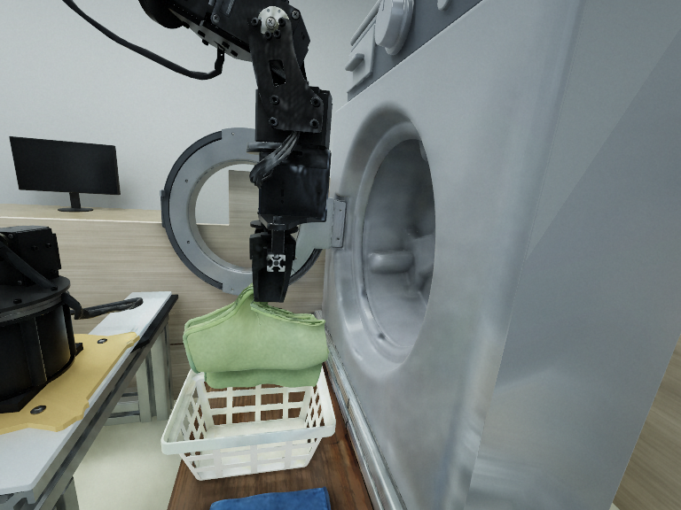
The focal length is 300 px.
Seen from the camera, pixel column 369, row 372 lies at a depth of 30.5 centimetres.
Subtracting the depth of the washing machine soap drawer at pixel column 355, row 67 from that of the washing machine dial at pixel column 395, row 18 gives -12.8 centimetres.
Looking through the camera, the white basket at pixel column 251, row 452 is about 26.5 centimetres away.
